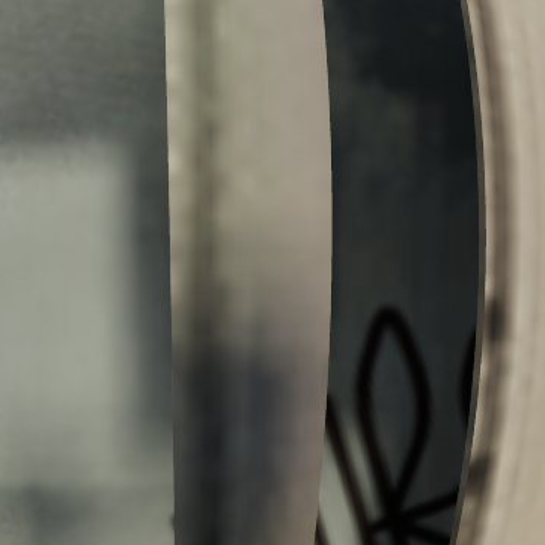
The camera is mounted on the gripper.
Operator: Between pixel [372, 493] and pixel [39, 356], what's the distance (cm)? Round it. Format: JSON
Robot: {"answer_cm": 8}
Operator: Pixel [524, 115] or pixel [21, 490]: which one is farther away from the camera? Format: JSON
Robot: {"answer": "pixel [21, 490]"}
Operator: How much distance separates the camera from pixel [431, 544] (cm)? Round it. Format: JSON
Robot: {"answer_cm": 12}
